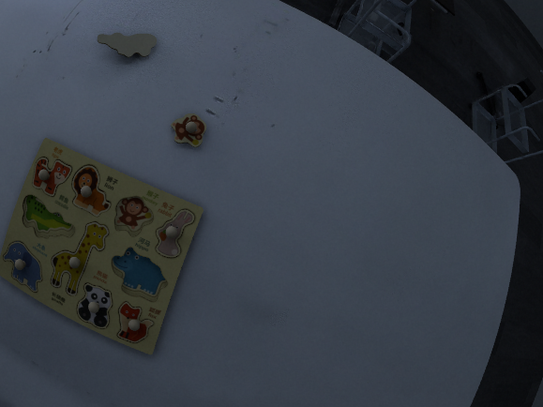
From where the picture was taken, pixel column 62, row 129 is about 0.275 meters away.
Along the camera's viewing axis, the trolley at column 375, row 18 is 1.056 meters out.
The range from the camera to pixel column 438, row 324 is 0.381 meters.
Pixel column 158, row 292 lies at roughly 0.283 meters from the camera.
Seen from the camera, the animal puzzle board at column 50, row 230 lies at a depth of 0.256 meters.
Pixel column 211, row 318 lies at a distance from the animal puzzle board at column 50, row 230 of about 0.214 meters.
Looking at pixel column 32, row 188 and pixel column 409, row 128, the camera sits closer to pixel column 32, row 188.
The depth of pixel column 16, row 124 is 0.255 meters.
